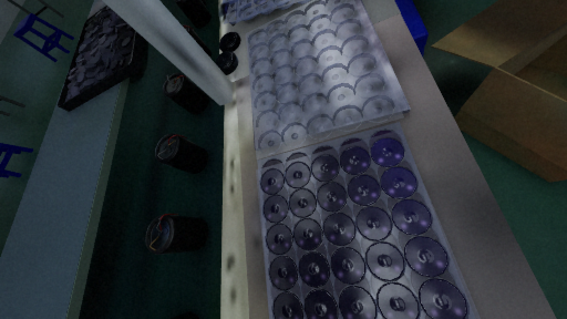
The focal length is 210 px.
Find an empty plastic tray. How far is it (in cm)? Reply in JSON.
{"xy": [333, 124], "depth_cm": 33.9}
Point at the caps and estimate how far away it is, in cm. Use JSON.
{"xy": [430, 294], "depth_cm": 23.5}
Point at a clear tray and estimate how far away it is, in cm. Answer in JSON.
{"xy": [416, 279], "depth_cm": 24.2}
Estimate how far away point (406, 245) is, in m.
0.257
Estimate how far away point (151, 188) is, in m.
0.506
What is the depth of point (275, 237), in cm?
32.0
